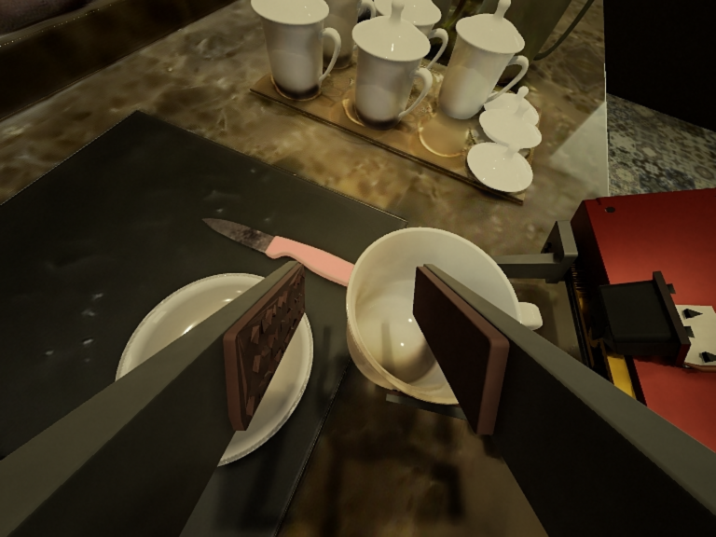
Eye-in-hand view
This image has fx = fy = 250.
Along the camera's viewing axis, the knife seen at (307, 254) is 26.5 centimetres out.
Along the camera's viewing axis, point (31, 92) is 33.1 centimetres out.
Along the camera's viewing axis, point (696, 299) is 11.1 centimetres out.
Along the camera's viewing axis, the white tea mug seen at (386, 96) is 33.1 centimetres out.
Along the camera's viewing axis, point (214, 8) is 49.1 centimetres out.
Along the camera's viewing axis, point (534, 84) is 51.1 centimetres out.
The z-distance from the camera to point (298, 89) is 37.5 centimetres.
